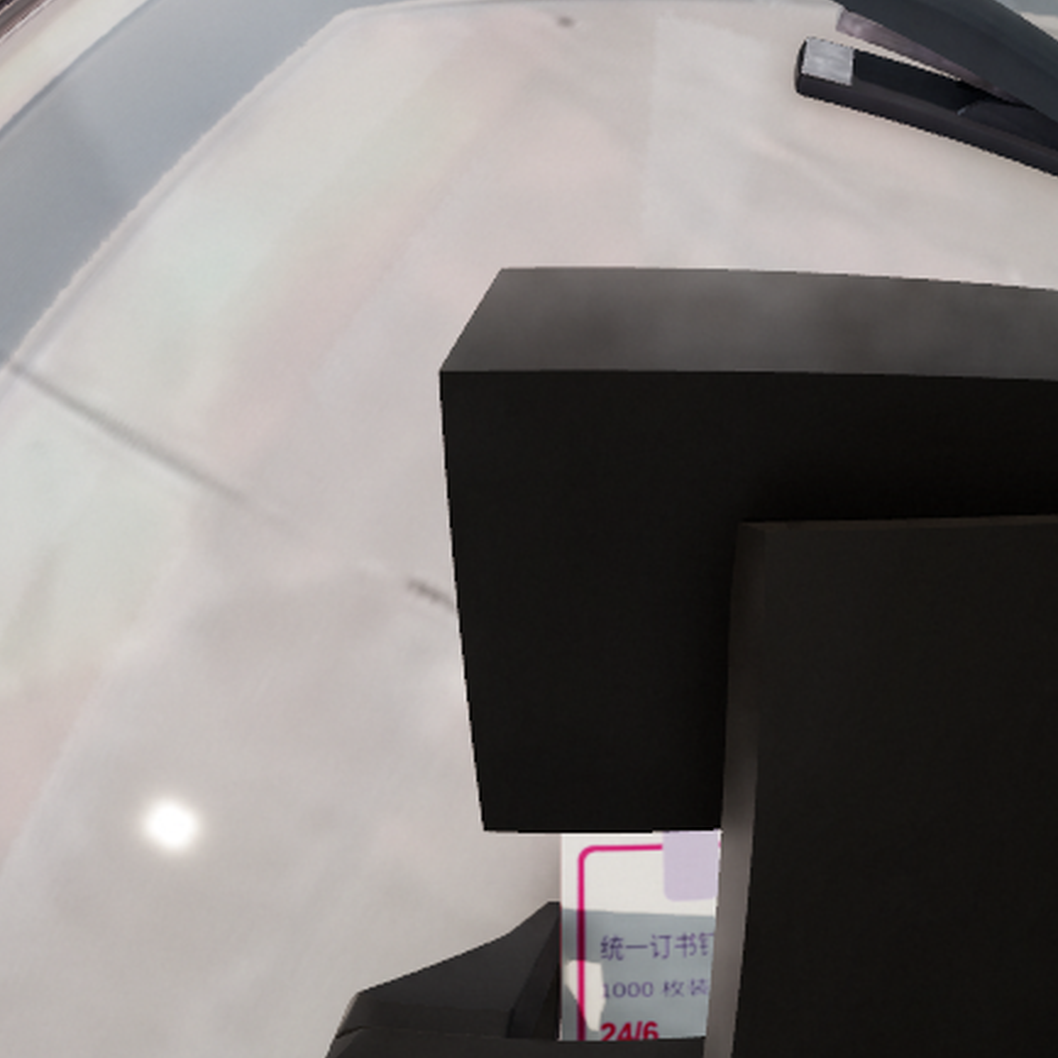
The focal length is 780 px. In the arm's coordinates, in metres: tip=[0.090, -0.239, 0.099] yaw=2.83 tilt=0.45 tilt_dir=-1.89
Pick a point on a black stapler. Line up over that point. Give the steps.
Black stapler: at (988, 50)
Where the gripper would land: (656, 918)
Error right in the image ≈ 0.121 m
Error up in the image ≈ 0.240 m
Image right, in the arm's axes = (cos(yaw), sin(yaw)) = (cos(2.83), sin(2.83)) = (-0.952, 0.307)
Image up, in the arm's axes = (-sin(yaw), cos(yaw)) = (-0.307, -0.952)
Move = error right × image right + error up × image up = 0.121 × (-0.952, 0.307) + 0.240 × (-0.307, -0.952) = (-0.189, -0.191) m
Goal = tip + move = (0.090, -0.239) + (-0.189, -0.191) = (-0.099, -0.430) m
Distance to move = √((-0.189)² + (-0.191)²) = 0.269 m
Lined up to begin with (within 0.02 m)? 0.269 ≥ 0.02, so no
